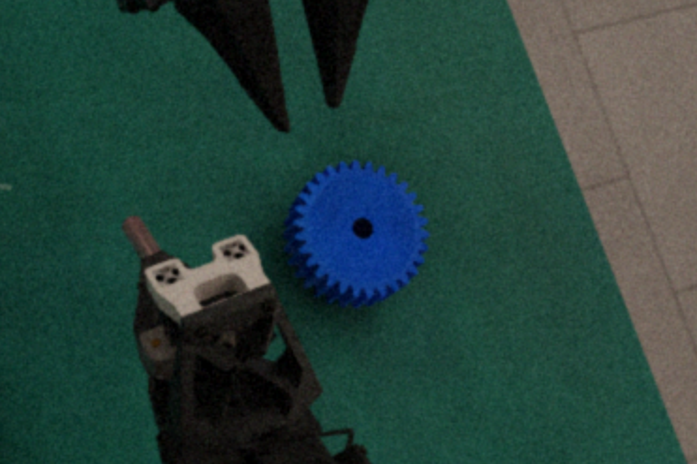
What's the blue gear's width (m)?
0.097
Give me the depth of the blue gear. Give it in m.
0.621
